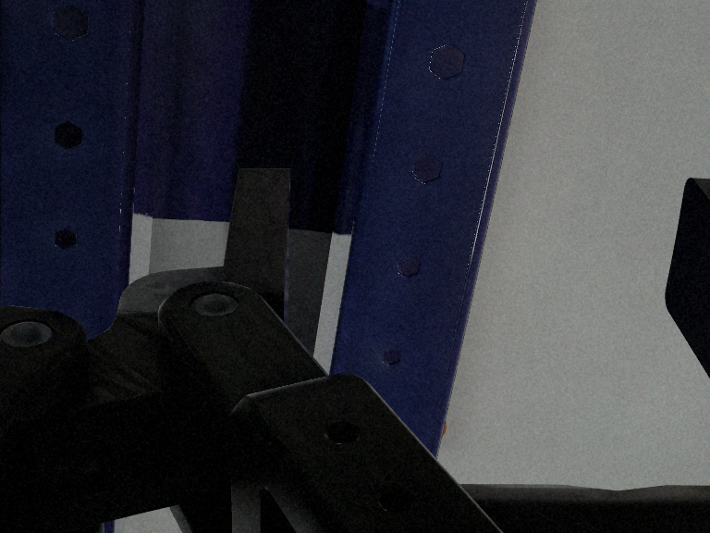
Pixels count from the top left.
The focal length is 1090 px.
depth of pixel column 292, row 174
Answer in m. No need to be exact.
approx. 0.29 m
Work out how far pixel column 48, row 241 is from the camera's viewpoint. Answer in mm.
approx. 212 mm
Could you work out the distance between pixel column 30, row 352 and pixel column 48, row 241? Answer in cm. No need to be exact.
approx. 11 cm
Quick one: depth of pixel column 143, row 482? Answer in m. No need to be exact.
approx. 0.11 m
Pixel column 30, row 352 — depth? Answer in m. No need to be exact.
approx. 0.10 m
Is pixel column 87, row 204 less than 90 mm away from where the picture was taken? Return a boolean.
false
